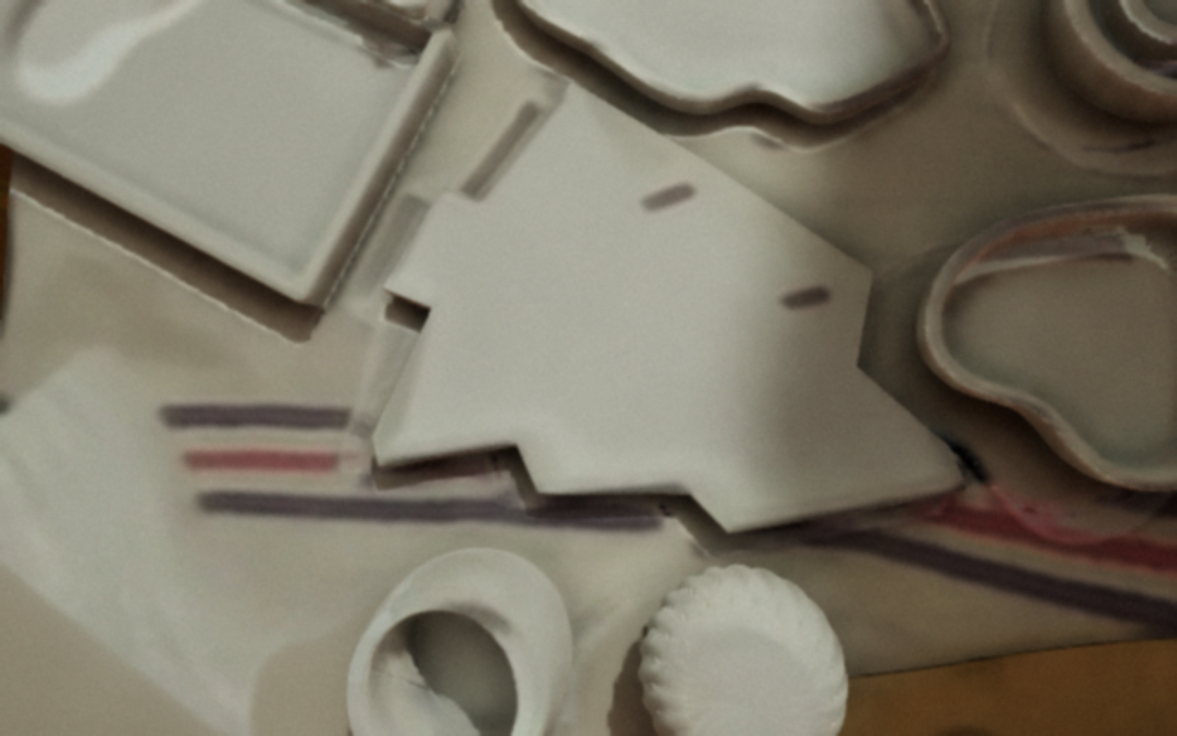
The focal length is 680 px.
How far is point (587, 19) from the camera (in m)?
0.197
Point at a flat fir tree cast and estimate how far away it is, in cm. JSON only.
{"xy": [705, 295], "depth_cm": 18.0}
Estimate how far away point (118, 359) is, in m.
0.213
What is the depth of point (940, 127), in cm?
18.5
